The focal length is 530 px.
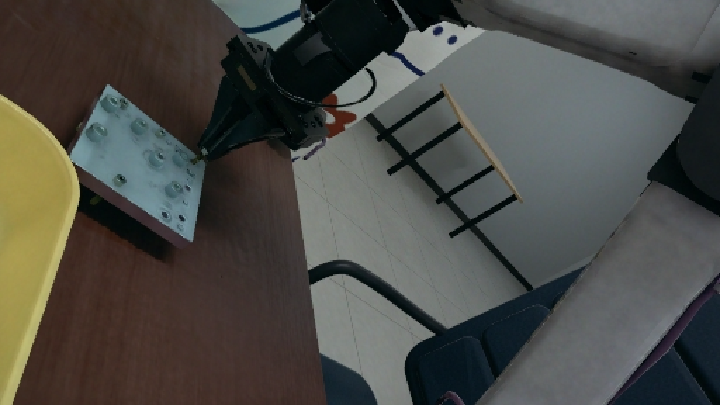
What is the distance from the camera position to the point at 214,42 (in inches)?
31.12

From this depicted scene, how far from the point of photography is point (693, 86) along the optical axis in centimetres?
31.7

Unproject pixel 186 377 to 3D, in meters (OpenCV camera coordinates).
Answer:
(-0.128, 0.129, 0.390)

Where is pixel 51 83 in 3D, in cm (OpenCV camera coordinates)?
(-25.9, -10.0, 44.4)

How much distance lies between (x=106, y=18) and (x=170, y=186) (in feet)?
0.868

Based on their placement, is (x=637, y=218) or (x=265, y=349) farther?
(x=265, y=349)

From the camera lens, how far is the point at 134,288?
0.396 m

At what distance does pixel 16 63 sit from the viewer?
0.423 m

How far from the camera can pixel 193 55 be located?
705 mm

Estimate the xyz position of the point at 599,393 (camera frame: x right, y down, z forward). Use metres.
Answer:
(0.133, 0.106, 0.295)

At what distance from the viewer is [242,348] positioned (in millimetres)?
461

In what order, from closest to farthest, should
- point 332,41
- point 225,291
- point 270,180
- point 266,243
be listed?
point 332,41 → point 225,291 → point 266,243 → point 270,180

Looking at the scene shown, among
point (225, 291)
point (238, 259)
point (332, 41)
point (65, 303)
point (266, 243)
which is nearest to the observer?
point (65, 303)

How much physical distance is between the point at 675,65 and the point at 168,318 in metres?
0.384

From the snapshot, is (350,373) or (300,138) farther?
(350,373)

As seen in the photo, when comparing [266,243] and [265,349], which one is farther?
[266,243]

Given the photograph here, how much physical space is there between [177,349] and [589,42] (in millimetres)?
360

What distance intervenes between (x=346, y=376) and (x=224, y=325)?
720mm

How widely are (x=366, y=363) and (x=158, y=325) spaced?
77.22 inches

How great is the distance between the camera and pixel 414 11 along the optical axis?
0.423 m

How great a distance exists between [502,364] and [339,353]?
3.787ft

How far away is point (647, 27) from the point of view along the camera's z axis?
314mm

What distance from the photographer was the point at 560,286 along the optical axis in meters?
1.107
